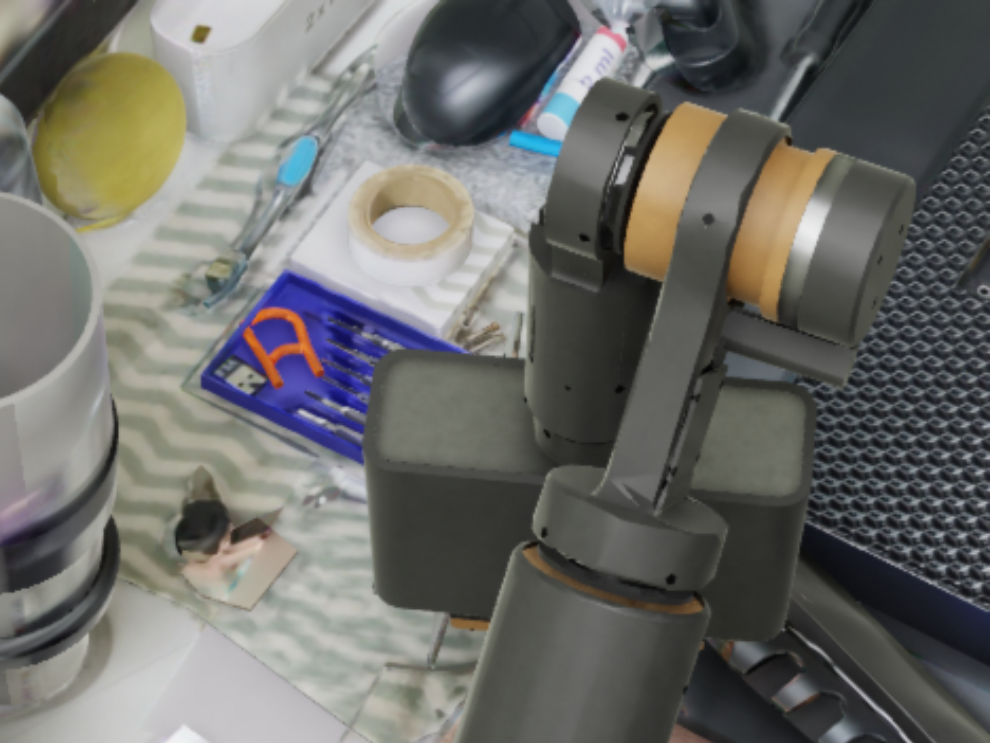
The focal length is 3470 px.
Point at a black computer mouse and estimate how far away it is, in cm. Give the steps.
Location: (477, 58)
Edge pixels: (404, 75), (553, 75)
Apparent size = 553 − 404 = 149 px
True size ≈ 7.0 cm
Depth = focal length × true size / apparent size = 3470 × 7.0 / 149 = 163.0 cm
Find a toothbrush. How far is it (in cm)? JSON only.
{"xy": [290, 172], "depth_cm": 152.2}
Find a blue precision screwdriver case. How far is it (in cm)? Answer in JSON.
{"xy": [303, 288], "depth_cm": 149.6}
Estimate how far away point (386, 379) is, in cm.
112.7
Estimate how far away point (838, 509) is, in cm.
137.0
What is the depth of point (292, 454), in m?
1.453
